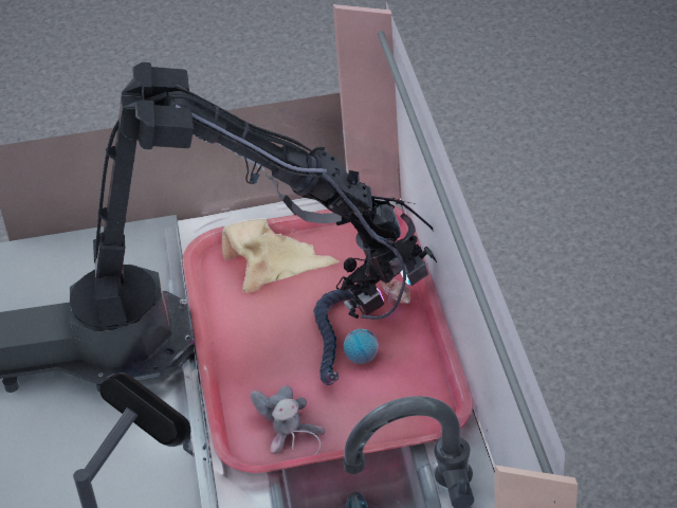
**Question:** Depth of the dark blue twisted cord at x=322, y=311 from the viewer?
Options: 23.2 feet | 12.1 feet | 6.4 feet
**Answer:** 6.4 feet

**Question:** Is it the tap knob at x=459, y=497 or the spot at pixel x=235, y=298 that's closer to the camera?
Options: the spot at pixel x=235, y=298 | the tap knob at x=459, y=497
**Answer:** the tap knob at x=459, y=497

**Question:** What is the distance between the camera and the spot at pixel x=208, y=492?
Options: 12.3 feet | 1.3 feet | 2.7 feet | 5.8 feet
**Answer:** 5.8 feet

